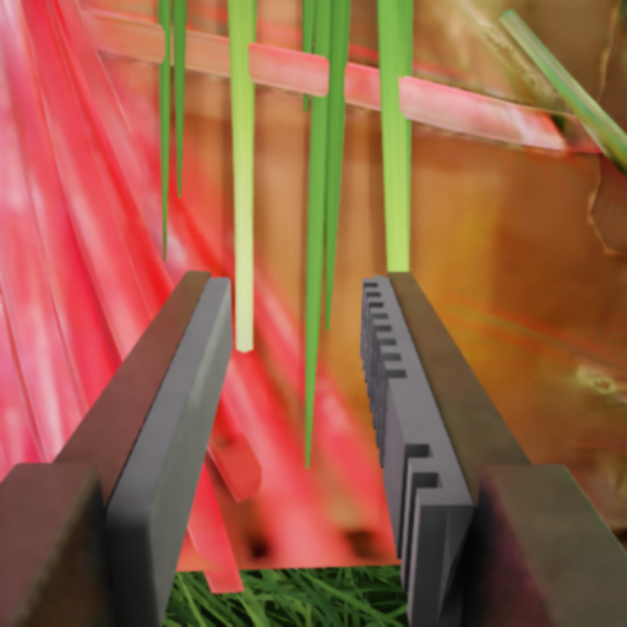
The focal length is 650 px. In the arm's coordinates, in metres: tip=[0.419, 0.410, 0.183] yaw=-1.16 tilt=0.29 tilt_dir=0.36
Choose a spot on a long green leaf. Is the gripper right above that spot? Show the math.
Long green leaf: pixel (396, 60)
Going straight down, the gripper lands at: (297, 284)
Offset right in the picture ≈ 0.032 m
Offset up in the picture ≈ 0.072 m
Picture right, in the arm's axes = (cos(yaw), sin(yaw)) = (cos(-1.16), sin(-1.16)) = (0.399, -0.917)
Picture up, in the arm's axes = (-sin(yaw), cos(yaw)) = (0.917, 0.399)
Move = offset right × picture right + offset up × picture up = 0.032 × (0.399, -0.917) + 0.072 × (0.917, 0.399) = (0.079, -0.001) m
Target = tip + move = (0.419, 0.410) + (0.079, -0.001) = (0.498, 0.409) m
Length of the move = √(0.079² + (-0.001)²) = 0.079 m
Lined up (within 0.02 m)? 0.079 ≥ 0.02, so no
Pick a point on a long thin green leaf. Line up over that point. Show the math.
Long thin green leaf: pixel (164, 7)
Going straight down, the gripper lands at: (297, 284)
Offset right in the picture ≈ -0.042 m
Offset up in the picture ≈ 0.088 m
Picture right, in the arm's axes = (cos(yaw), sin(yaw)) = (cos(-1.16), sin(-1.16)) = (0.399, -0.917)
Picture up, in the arm's axes = (-sin(yaw), cos(yaw)) = (0.917, 0.399)
Move = offset right × picture right + offset up × picture up = -0.042 × (0.399, -0.917) + 0.088 × (0.917, 0.399) = (0.064, 0.074) m
Target = tip + move = (0.419, 0.410) + (0.064, 0.074) = (0.483, 0.484) m
Length of the move = √(0.064² + 0.074²) = 0.098 m
Lined up already (within 0.02 m)? 0.098 ≥ 0.02, so no
